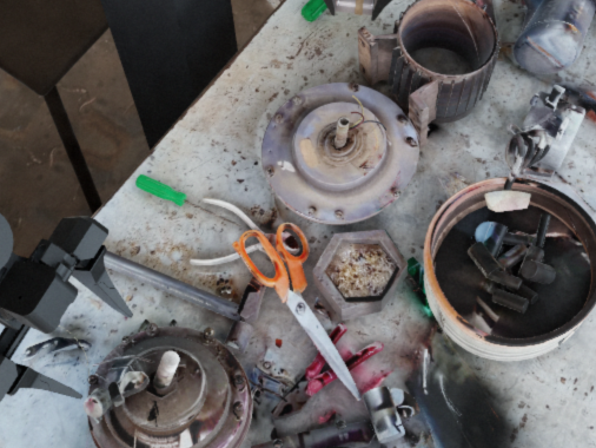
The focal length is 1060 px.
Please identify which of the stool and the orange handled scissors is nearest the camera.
The orange handled scissors.
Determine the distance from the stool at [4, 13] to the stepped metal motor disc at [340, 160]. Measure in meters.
About 0.87 metres.
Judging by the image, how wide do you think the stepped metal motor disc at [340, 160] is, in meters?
About 0.20 metres.
